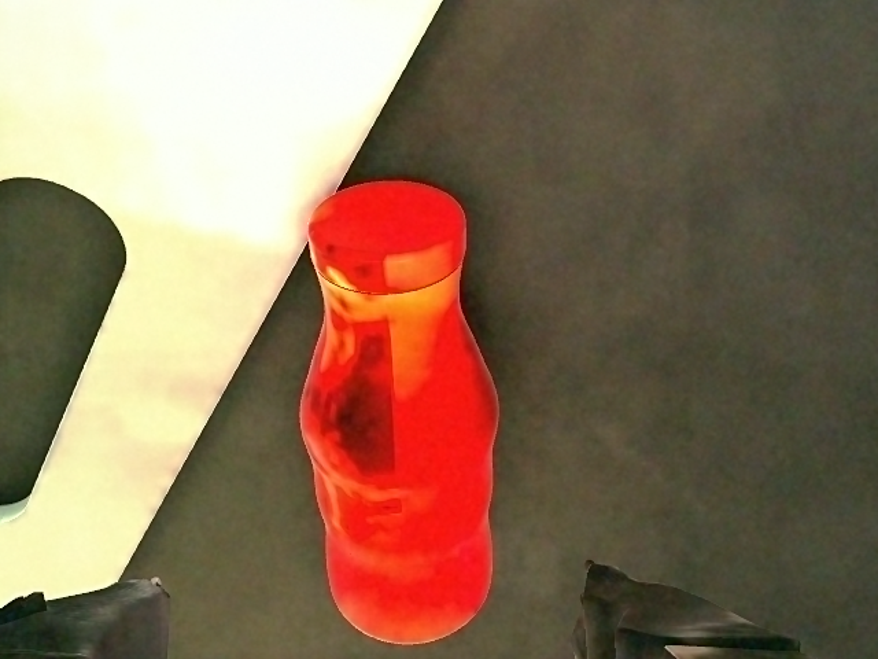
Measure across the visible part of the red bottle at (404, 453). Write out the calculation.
Physical size ≈ 2.7 cm
Opposite edges: (311, 459), (492, 449)
Size in the image = √((492 - 311)² + (459 - 449)²) = 181 px
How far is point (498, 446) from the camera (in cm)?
16.7
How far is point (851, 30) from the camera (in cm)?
11.8
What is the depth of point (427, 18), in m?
0.110
